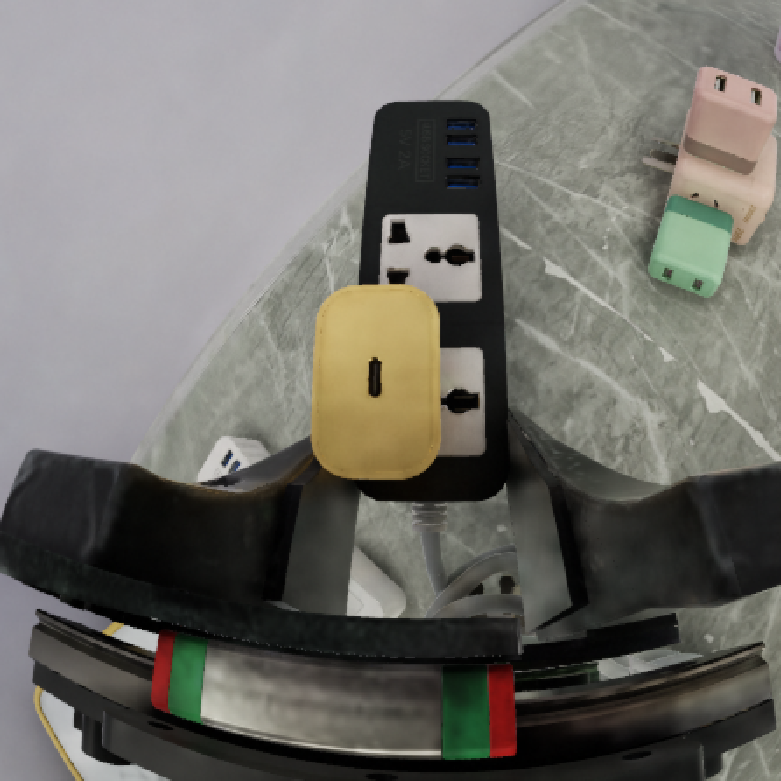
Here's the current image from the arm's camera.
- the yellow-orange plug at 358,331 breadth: 3 cm.
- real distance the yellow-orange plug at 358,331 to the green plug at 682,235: 19 cm.
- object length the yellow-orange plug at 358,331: 4 cm.
